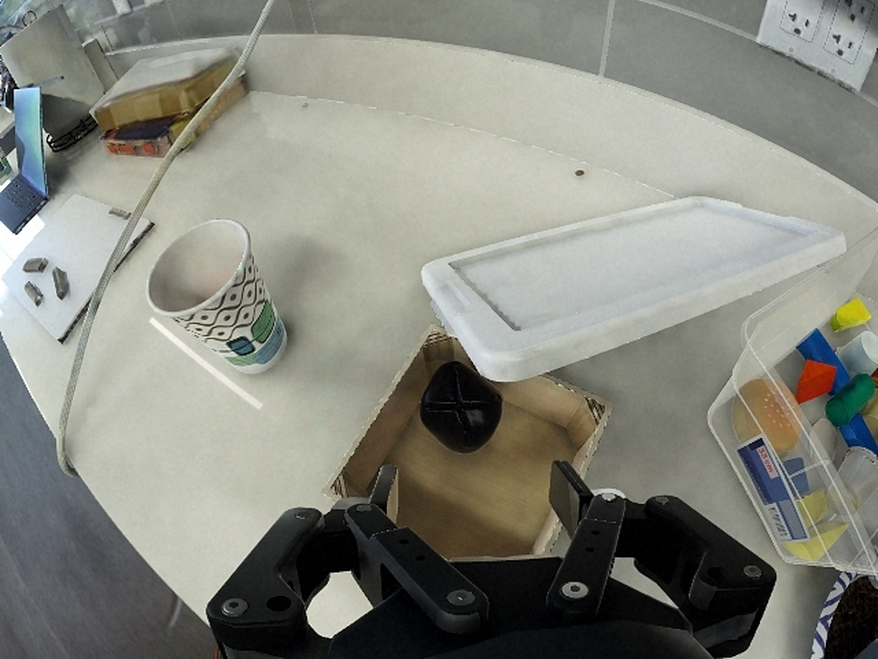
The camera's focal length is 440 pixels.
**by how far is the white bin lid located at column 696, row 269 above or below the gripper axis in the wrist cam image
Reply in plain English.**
Target offset 3.9 inches up.

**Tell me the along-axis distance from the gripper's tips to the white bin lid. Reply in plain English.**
3.3 inches in the pointing direction.

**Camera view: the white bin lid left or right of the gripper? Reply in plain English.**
Pretty sure it's right.

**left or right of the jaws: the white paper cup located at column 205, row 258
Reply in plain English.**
Hmm, left.

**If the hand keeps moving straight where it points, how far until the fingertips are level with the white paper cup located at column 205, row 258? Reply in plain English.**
Approx. 5.6 inches.

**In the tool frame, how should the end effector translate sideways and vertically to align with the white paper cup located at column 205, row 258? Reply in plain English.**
It's 8.1 inches left and 4.4 inches up in the gripper's frame.

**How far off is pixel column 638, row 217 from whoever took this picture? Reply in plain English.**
Depth: 15.3 inches.

